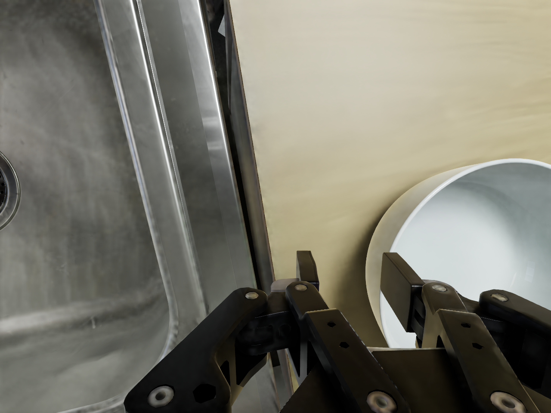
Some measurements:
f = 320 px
Along the gripper's pointing direction, the point at <7, 246> lies ahead of the fingertips by 19.8 cm.
Along the gripper's pointing direction, the point at <25, 288> lies ahead of the fingertips by 19.4 cm.
Along the gripper's pointing direction, the point at <447, 150> lies ahead of the fingertips by 12.4 cm.
From the hand camera's perspective, the point at <447, 150> is offset from the gripper centerline by 5.2 cm up.
For alignment with the point at <447, 150>, the direction of travel is right.
